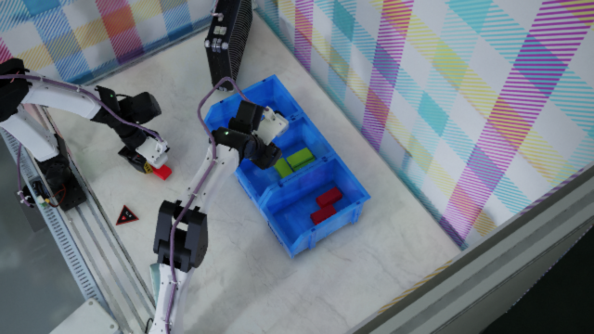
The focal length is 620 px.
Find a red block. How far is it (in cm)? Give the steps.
Position in the image: (329, 199)
Endpoints: (318, 204), (339, 192)
Size in the image = sqrt((339 - 318)^2 + (204 - 192)^2) = 24 px
Real size: about 6.5 cm
Depth = focal length * real size / size in the image = 620 * 6.5 / 24 = 167.9 cm
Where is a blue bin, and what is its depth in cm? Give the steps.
Position in the image: (297, 194)
Endpoints: (272, 231), (357, 179)
Size in the image = sqrt((357 - 272)^2 + (231 - 179)^2) = 100 px
Real size: about 24.9 cm
Depth = focal length * real size / size in the image = 620 * 24.9 / 100 = 154.4 cm
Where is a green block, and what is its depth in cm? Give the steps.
Position in the image: (295, 157)
Endpoints: (288, 163), (310, 152)
Size in the image = sqrt((310 - 288)^2 + (163 - 152)^2) = 25 px
Real size: about 6.7 cm
Depth = focal length * real size / size in the image = 620 * 6.7 / 25 = 166.2 cm
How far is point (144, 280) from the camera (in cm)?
152.6
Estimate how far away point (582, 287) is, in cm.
230.3
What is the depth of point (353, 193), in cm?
158.1
